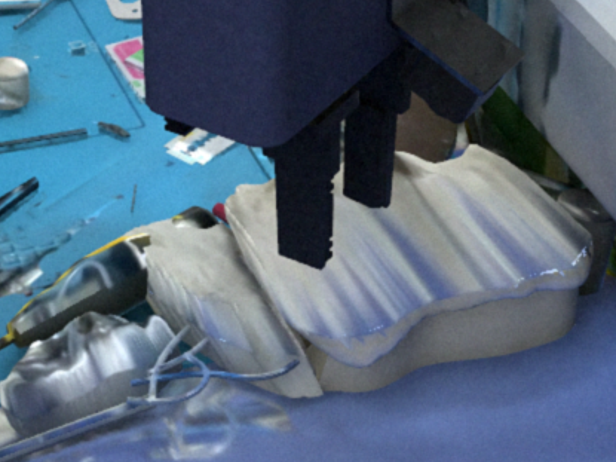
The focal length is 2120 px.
[request] Compute the depth of the black yellow handled screwdriver at (92, 285) in camera coordinates. I need it in centimeters. Use a full sentence.
[reply] Seen from the camera, the black yellow handled screwdriver at (92, 285) lies at a depth of 75.6 centimeters.
[request] What's the distance from my viewpoint to the spot at (266, 342)? I need it in centimeters. Use a full sentence.
[reply] The camera sees the spot at (266, 342) at a depth of 74.1 centimeters.
[request] Who's farther from the camera here, the spot at (313, 162) or the spot at (115, 309)? Use a full sentence.
[reply] Of the pair the spot at (313, 162) and the spot at (115, 309), the one farther out is the spot at (115, 309).
[request] Camera-to-spot at (71, 337) range? I need it in centimeters. Use a full sentence.
[reply] The spot at (71, 337) sits 74.1 centimeters from the camera.
